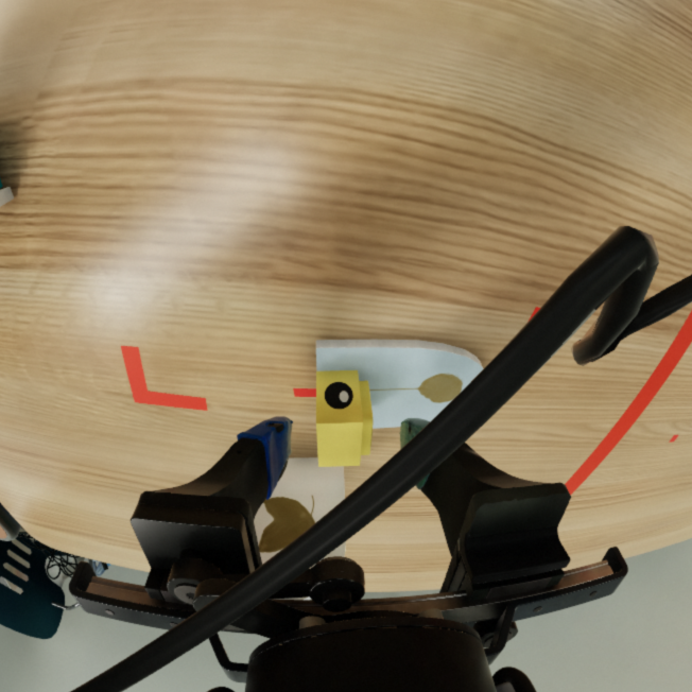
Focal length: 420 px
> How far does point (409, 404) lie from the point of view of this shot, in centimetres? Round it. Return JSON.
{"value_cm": 21}
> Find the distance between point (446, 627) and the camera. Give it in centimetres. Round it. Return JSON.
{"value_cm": 7}
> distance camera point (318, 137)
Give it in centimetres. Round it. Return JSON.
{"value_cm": 13}
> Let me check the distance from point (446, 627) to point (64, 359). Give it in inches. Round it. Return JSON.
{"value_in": 9}
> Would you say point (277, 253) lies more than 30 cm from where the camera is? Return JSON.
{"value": false}
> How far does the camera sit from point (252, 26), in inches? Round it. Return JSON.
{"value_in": 4}
